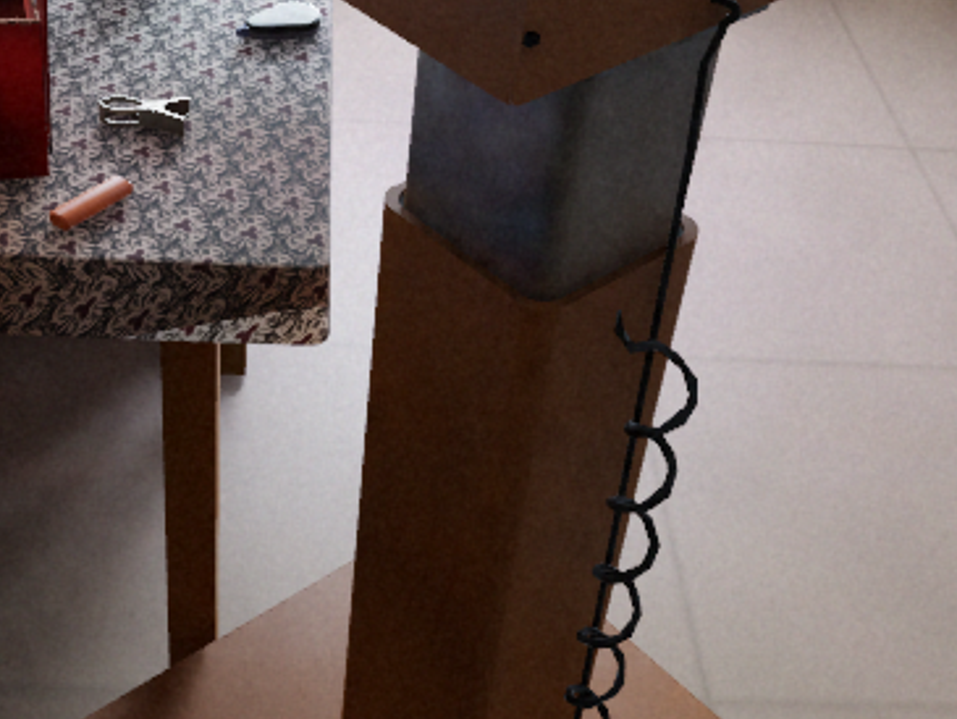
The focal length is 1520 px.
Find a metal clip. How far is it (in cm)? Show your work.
Position in the image: (174, 122)
Edge pixels: (99, 113), (185, 116)
Span in the image = √((185 - 99)² + (116 - 113)²) = 86 px
Physical span ≈ 7.0 cm
Depth = focal length × physical span / span in the image = 1520 × 7.0 / 86 = 123.7 cm
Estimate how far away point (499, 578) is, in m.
0.949
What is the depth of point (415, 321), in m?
0.904
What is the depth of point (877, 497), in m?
2.005
